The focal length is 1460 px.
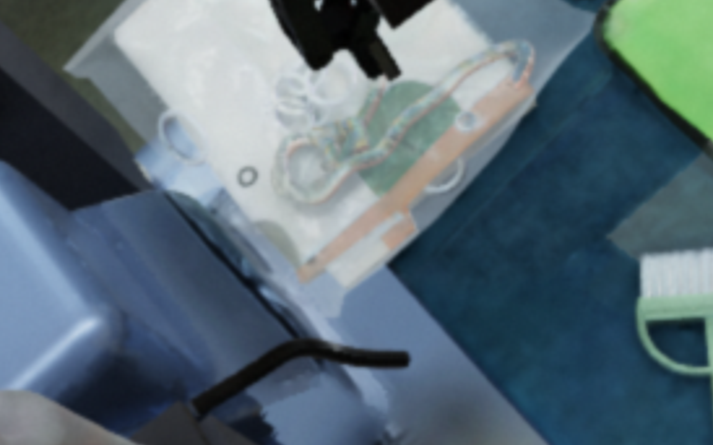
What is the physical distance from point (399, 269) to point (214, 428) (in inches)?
6.30

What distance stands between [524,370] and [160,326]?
12.59 inches

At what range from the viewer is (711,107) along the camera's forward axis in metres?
0.922

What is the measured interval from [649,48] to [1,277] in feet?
1.528

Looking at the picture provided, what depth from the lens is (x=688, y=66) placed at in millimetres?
936

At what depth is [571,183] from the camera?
36.92 inches

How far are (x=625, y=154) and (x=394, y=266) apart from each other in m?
0.165

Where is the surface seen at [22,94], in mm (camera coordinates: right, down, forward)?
(-269, -102, 1184)

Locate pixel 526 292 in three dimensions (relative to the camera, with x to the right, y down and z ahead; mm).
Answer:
(107, 44, 919)

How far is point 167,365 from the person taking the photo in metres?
1.057

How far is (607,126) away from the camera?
0.945 metres

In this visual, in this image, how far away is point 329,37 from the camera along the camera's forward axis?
0.603 meters

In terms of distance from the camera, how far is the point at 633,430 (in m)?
0.864

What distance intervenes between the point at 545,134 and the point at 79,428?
1.240 ft

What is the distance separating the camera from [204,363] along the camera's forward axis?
113.4 cm

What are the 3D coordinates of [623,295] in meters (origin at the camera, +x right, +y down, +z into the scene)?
(0.164, 0.045, 0.898)

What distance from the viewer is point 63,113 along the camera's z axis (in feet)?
4.173
